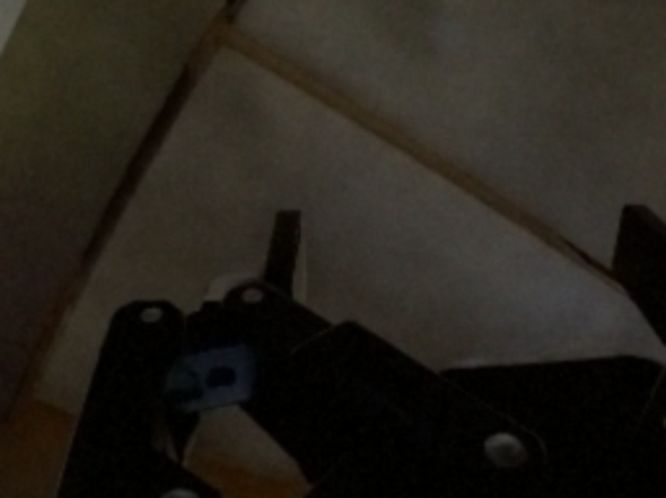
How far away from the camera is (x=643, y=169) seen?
0.212m

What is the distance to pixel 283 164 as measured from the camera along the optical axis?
0.171m

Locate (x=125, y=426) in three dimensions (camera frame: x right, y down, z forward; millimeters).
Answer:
(-30, 26, 83)

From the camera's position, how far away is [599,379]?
0.297 feet

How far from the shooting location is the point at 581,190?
0.209 meters

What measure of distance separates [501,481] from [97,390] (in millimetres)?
61

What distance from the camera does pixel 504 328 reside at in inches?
8.75

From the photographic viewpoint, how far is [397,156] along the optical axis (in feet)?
0.583

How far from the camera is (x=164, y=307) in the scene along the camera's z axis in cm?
11.0

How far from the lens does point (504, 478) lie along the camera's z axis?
0.068 meters

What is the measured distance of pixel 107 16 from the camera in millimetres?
142

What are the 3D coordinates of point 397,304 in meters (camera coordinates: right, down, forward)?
(0.022, 0.019, 0.205)

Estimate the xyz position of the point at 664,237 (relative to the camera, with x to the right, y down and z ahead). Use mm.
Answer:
(79, -2, 131)
